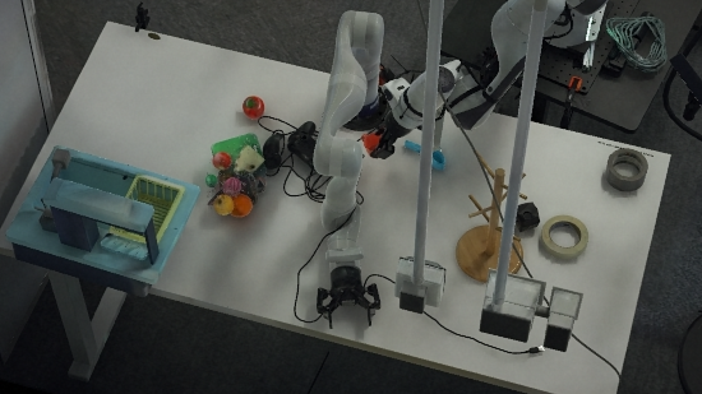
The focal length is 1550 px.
What is the depth value of the black faceted block located at (525, 214)? 12.6 feet.
What is the depth value of the spot at pixel (552, 12)? 11.6 feet.
What is the depth value of the toy dish rack located at (178, 199)? 12.4 feet.
What is the depth value of the spot at pixel (167, 307)? 15.0 feet.
